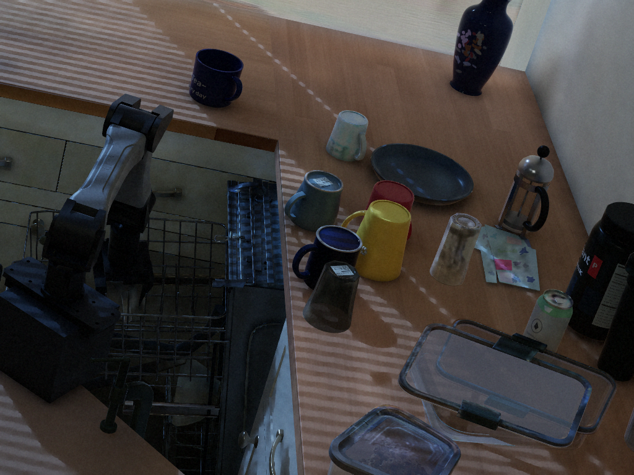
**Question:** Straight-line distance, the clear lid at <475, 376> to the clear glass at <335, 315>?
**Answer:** 0.27 m

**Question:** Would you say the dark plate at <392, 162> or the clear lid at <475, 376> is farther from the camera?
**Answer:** the dark plate

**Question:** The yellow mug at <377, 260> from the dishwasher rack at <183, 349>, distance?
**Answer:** 0.50 m

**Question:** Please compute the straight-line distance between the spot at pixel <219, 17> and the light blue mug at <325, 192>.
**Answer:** 0.89 m

